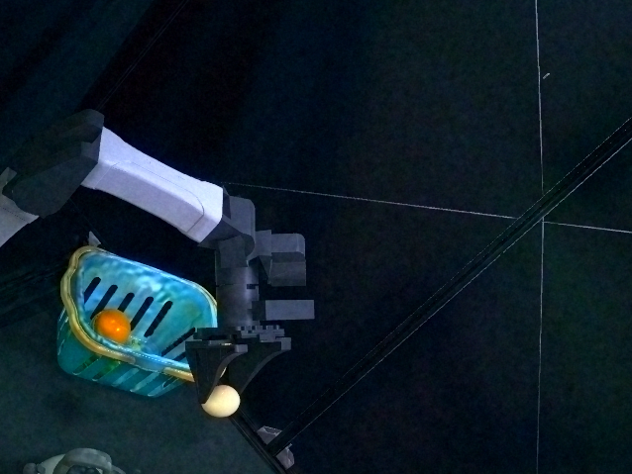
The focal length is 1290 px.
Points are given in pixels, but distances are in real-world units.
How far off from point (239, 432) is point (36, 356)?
0.359 m

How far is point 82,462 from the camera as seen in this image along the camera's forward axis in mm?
1684

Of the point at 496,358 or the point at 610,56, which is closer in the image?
the point at 610,56

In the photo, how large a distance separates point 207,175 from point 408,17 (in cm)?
43.4

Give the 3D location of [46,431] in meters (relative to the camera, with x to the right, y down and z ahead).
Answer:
(-0.385, 0.278, 1.840)

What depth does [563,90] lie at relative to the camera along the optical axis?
5.473 feet

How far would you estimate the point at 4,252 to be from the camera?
201.2 centimetres

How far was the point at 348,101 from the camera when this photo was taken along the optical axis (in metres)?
1.835

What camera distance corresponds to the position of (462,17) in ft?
5.616

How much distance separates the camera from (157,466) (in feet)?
6.315

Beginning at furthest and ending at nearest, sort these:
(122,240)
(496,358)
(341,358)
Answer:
(122,240) > (341,358) > (496,358)

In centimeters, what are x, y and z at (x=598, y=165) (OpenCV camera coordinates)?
(36.1, -9.1, 164.7)

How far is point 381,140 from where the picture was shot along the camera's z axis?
5.984 ft

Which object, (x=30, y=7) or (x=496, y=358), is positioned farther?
(x=496, y=358)

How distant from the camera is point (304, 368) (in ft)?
6.577

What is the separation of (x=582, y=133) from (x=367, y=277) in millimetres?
405

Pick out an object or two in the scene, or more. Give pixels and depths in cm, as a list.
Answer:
- teal basket (142, 364): 187.5 cm
- egg (219, 397): 172.6 cm

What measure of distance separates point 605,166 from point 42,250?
0.912 m
